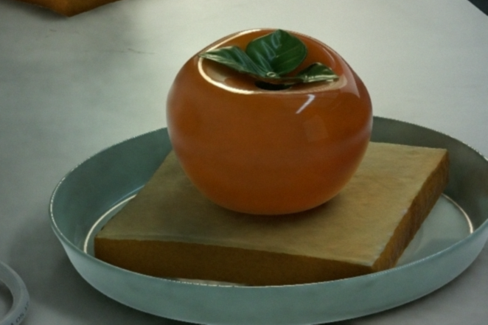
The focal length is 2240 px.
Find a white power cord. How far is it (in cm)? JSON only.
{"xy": [18, 312], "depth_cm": 85.6}
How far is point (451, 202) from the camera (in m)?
0.94
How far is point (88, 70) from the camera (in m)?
1.12
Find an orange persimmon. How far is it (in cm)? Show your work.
Position in the image: (286, 102)
Edges: (166, 121), (373, 121)
Size in pixels = 373 − 166 = 207 px
Physical size ≈ 8.0 cm
Distance from the camera = focal length × physical size ÷ size in pixels = 2240 × 8.0 ÷ 207 = 86.6 cm
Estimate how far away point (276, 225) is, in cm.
87.6
